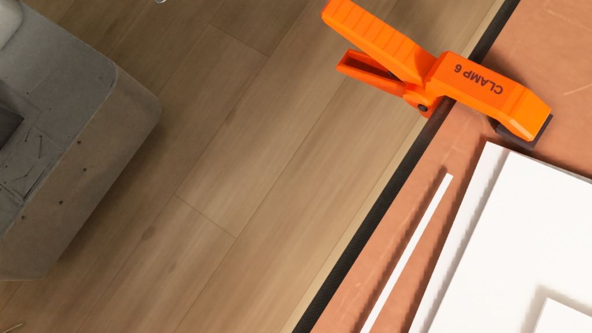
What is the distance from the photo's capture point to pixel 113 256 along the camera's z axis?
1.07 m

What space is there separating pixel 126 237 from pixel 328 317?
0.90 meters

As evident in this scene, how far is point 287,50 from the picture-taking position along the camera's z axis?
1115mm

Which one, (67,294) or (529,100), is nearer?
(529,100)

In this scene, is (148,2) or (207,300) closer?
(207,300)

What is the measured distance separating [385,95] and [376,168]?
17.0cm

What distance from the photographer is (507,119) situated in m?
0.27

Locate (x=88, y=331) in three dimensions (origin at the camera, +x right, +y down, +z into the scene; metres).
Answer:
(-0.465, 0.370, 1.040)

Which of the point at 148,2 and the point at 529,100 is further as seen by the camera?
the point at 148,2

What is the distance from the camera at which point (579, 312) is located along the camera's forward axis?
0.25 meters

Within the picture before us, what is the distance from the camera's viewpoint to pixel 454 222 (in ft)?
0.90

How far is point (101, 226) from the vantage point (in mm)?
1094

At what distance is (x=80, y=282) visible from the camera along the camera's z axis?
107.1 centimetres

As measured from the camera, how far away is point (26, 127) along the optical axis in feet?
2.94

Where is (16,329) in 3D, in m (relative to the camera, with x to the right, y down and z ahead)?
(-0.646, 0.376, 1.072)

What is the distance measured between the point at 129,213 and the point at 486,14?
3.082ft

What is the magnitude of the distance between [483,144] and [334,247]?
0.73 metres
